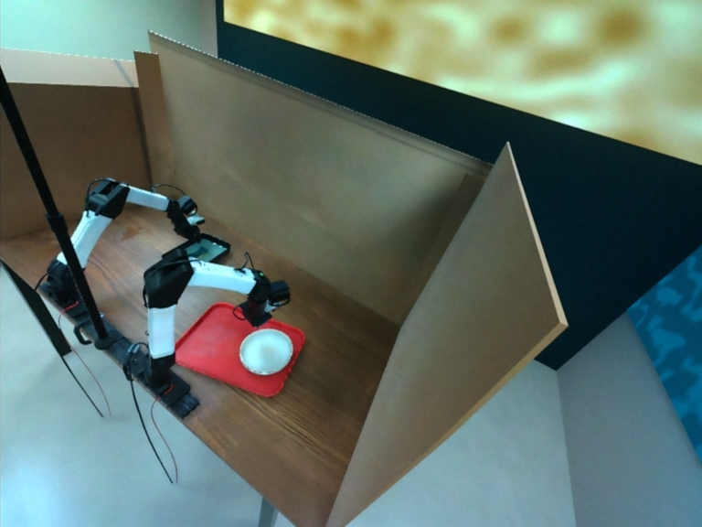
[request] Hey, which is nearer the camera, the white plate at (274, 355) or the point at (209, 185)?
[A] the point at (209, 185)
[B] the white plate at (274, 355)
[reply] B
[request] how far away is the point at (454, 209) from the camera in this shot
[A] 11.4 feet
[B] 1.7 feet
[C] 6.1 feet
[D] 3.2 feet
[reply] D
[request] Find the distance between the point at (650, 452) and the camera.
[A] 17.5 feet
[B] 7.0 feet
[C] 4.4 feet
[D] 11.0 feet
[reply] C
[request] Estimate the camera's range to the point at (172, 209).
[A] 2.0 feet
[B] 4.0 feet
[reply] B
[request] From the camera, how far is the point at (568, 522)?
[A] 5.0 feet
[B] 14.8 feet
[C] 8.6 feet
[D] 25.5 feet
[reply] A
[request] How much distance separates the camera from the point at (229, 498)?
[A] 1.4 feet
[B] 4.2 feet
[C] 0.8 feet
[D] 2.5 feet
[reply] B
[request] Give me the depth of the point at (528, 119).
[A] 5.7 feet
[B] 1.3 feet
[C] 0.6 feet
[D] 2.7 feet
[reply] A
